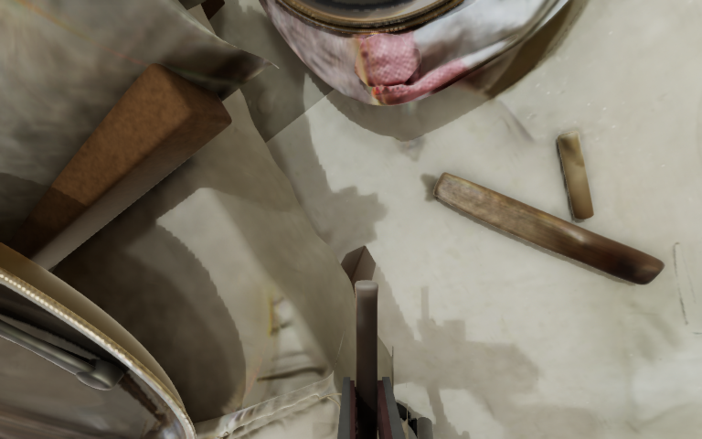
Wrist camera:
Pointing the fingers straight at the wooden peg located at 570,139 calls for a shift of 25.8 centimetres right and 16.5 centimetres up.
The approach-axis offset between the TCP and the brown wooden bar located at 465,195 is 22.0 centimetres.
The brown wooden bar located at 465,195 lies to the gripper's right.
The dark grey utensil located at 101,370 is located 16.2 centimetres from the end effector's fingertips.
In the left-right direction, the plate located at 404,25 is displaced from the claw by 4.3 centimetres right.
Aiming the end effector at the plate located at 404,25 requires, in the camera image, a move up.
